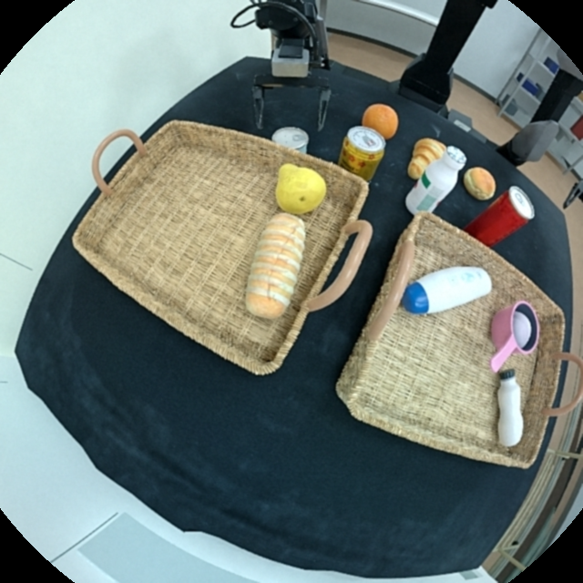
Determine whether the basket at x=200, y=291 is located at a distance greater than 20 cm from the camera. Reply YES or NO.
YES

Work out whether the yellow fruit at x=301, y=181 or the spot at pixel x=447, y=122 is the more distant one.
The spot at pixel x=447, y=122

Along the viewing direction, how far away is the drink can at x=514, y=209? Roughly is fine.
24 cm

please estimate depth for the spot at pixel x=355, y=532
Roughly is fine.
24 cm

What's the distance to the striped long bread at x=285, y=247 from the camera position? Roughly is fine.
30 cm

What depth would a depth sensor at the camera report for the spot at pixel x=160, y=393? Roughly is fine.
29 cm

